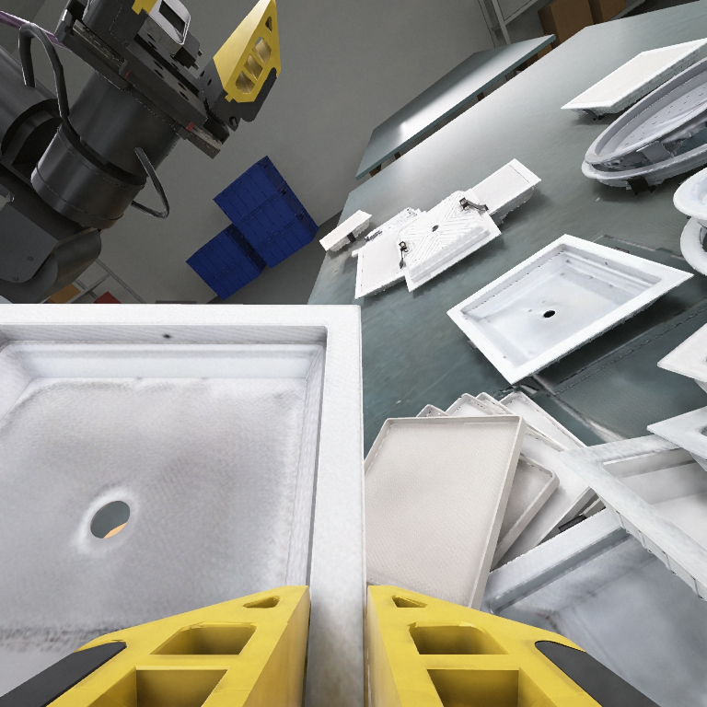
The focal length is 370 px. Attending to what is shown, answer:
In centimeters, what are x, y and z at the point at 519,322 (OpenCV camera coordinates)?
(16.4, -3.0, 36.5)

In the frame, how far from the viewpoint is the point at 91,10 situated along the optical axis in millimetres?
190

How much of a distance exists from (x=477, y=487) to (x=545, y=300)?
0.226m

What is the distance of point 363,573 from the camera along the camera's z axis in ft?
0.263

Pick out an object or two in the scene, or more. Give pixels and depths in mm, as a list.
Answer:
- round housing (664, 110): 443 mm
- square light (456, 231): 525 mm
- square housing (604, 276): 336 mm

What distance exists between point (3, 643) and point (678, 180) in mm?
592

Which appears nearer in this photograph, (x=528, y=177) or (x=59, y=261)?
(x=59, y=261)

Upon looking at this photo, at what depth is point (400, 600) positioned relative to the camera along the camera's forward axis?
0.067m

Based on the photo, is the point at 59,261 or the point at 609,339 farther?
the point at 609,339

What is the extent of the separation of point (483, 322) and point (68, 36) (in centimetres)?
37.9

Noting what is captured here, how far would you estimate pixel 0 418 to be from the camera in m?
0.130

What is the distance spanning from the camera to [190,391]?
13.9cm

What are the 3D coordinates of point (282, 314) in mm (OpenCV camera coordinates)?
(-27, -15, 138)

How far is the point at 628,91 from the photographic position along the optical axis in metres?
0.559

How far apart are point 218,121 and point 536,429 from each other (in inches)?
12.54

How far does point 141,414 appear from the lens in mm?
132

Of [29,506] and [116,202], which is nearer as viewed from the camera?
[29,506]

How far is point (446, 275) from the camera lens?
0.552 metres
